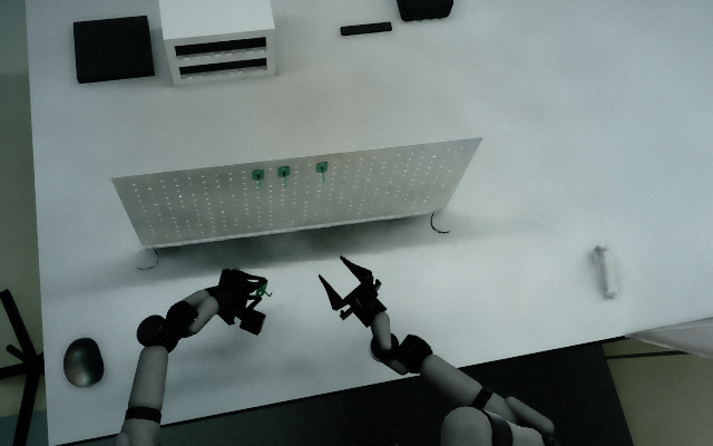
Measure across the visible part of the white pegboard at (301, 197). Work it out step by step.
Physical size ≈ 71.9 cm
Edge pixels: (128, 217), (459, 180)
Size in pixels = √((459 − 128)² + (217 − 180)²) = 333 px
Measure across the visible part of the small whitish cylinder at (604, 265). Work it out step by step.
Physical size ≈ 12.2 cm
Edge pixels: (597, 244), (615, 293)
Size in pixels = √((615 − 597)² + (293 − 244)²) = 52 px
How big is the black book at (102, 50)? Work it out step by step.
Physical size ≈ 18.8 cm
Edge pixels: (74, 53), (151, 45)
Size in pixels = √((151 − 74)² + (53 − 45)²) = 77 px
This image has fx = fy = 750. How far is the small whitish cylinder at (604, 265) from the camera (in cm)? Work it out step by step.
Distance from the camera = focal length × physical size / size in pixels = 750 × 12.2 / 52 = 176.0 cm
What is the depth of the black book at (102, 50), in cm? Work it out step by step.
Distance from the camera = focal length × physical size / size in pixels = 750 × 18.8 / 77 = 183.1 cm
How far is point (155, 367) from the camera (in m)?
1.379
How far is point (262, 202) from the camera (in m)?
1.593
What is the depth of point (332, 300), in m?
1.499
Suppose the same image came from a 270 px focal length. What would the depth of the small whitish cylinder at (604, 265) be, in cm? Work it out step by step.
Distance from the camera = focal length × physical size / size in pixels = 270 × 12.2 / 52 = 63.3 cm
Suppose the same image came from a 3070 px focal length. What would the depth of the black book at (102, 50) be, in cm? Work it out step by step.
Distance from the camera = focal length × physical size / size in pixels = 3070 × 18.8 / 77 = 749.6 cm
